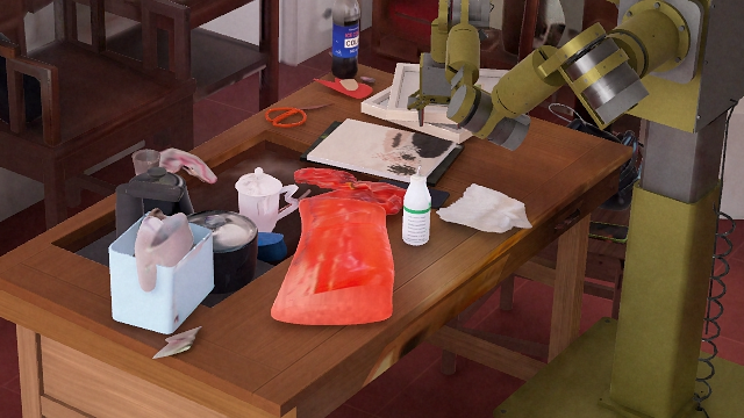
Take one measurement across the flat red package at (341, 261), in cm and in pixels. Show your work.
Real size: about 18.9 cm
Opposite edges: (292, 260), (394, 264)
Size in pixels = sqrt((394 - 292)^2 + (264 - 260)^2) = 102 px
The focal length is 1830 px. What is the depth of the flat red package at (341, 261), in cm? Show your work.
Distance = focal length * real size / size in pixels = 1830 * 18.9 / 102 = 339.1 cm
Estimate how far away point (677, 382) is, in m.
3.820
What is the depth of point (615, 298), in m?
4.239
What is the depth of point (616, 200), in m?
4.275
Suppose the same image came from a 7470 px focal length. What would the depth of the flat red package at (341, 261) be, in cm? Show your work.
Distance = focal length * real size / size in pixels = 7470 * 18.9 / 102 = 1384.1 cm
